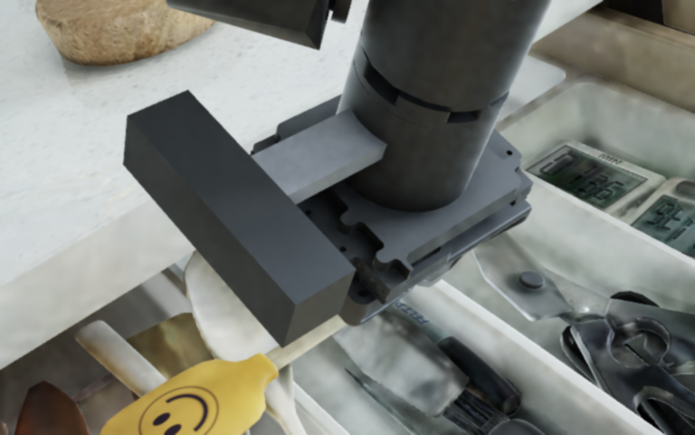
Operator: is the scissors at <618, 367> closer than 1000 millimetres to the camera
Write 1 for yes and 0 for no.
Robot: 1
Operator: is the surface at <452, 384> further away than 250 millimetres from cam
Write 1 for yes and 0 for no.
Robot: 1
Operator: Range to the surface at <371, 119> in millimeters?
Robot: 376
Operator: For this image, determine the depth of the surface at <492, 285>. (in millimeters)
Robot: 552
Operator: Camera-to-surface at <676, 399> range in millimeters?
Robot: 487
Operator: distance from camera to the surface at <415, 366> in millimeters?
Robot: 555
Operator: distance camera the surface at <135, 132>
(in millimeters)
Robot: 361
